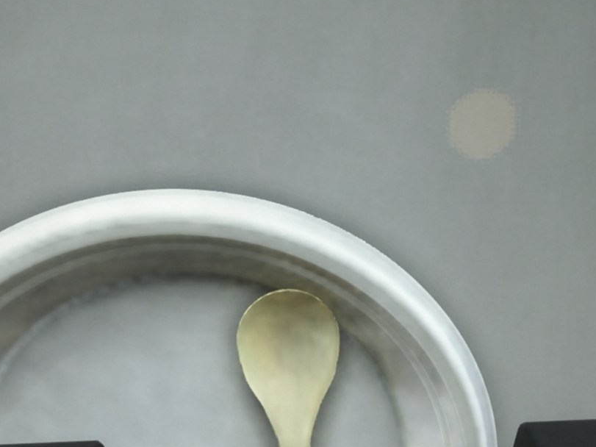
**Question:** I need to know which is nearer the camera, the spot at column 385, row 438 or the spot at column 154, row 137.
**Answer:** spot at column 154, row 137

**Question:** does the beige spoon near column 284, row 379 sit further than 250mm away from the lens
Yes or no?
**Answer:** No.

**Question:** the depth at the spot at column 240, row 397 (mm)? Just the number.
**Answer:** 193

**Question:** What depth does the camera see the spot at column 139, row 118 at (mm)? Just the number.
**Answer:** 171

